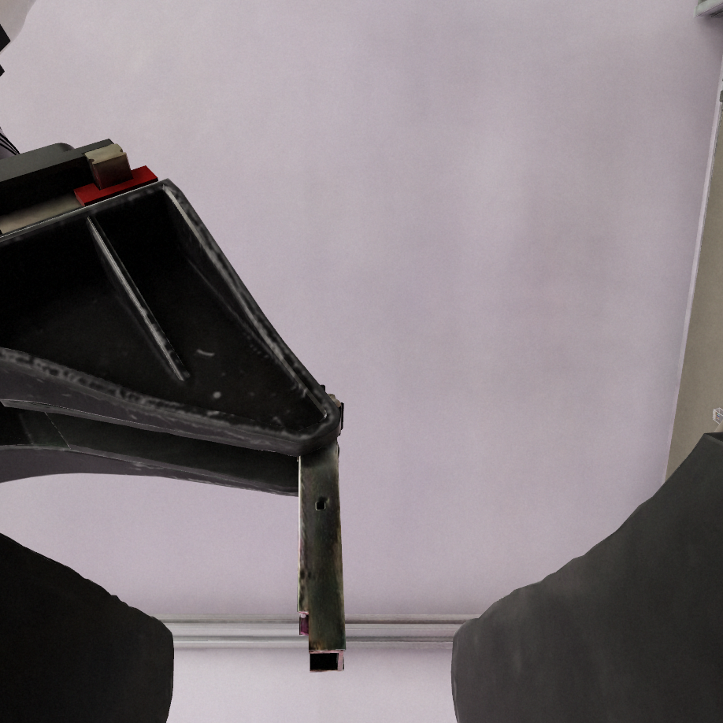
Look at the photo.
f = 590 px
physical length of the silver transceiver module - 1.6 inches.
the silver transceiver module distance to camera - 4.5 inches.
